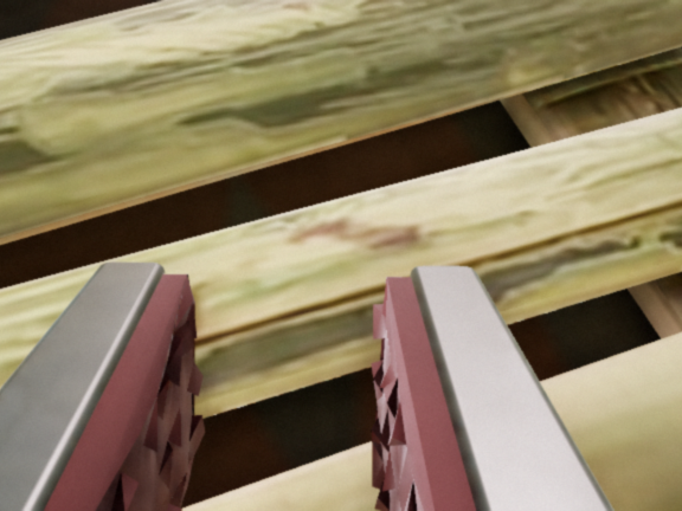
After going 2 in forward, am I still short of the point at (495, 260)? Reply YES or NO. NO
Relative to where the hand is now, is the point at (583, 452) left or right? right
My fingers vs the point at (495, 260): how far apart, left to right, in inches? right: 0.9 in
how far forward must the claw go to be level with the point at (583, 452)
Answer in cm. approx. 0.7 cm
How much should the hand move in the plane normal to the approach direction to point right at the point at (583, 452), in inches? right: 1.1 in, then down: 0.5 in
